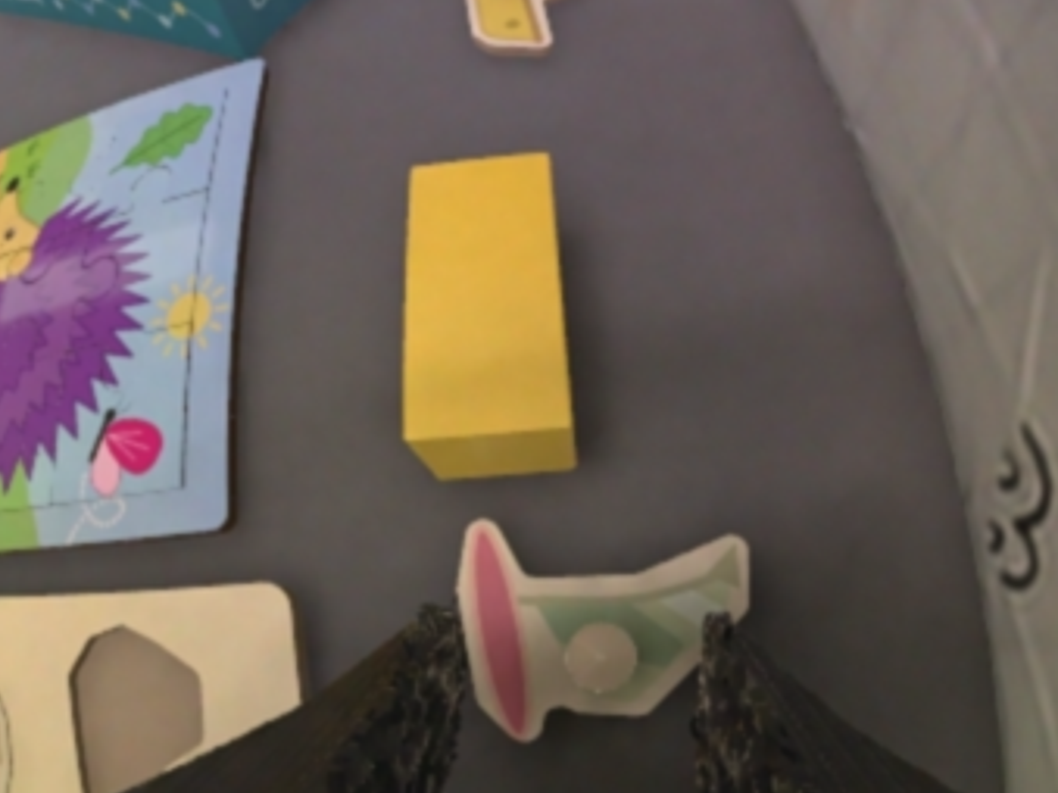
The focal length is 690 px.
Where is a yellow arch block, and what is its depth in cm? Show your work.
Position in the image: (504, 248)
Endpoints: (465, 159), (492, 473)
Span in the image = sqrt((492 - 465)^2 + (473 - 159)^2) = 315 px
True span ≈ 6.3 cm
Depth = focal length * true span / span in the image = 690 * 6.3 / 315 = 13.8 cm
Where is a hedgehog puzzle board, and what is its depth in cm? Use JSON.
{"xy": [238, 129], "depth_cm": 16.9}
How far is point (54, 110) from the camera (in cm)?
18.8
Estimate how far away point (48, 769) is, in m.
0.110
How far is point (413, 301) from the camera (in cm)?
12.2
